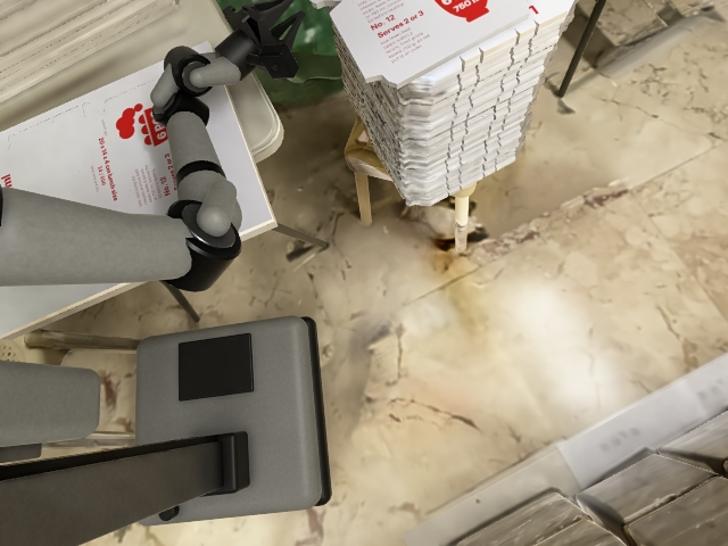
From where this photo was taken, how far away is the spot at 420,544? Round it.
120 cm
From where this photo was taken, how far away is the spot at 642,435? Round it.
119 cm
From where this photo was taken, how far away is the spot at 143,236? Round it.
44 cm
